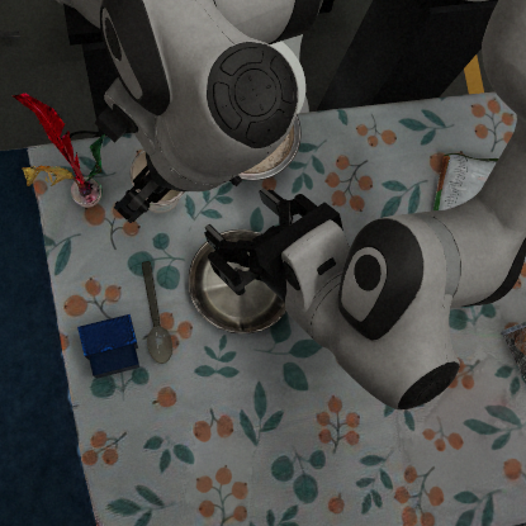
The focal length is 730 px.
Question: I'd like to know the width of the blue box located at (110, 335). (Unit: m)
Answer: 0.063 meters

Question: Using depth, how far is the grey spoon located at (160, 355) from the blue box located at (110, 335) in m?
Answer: 0.085 meters

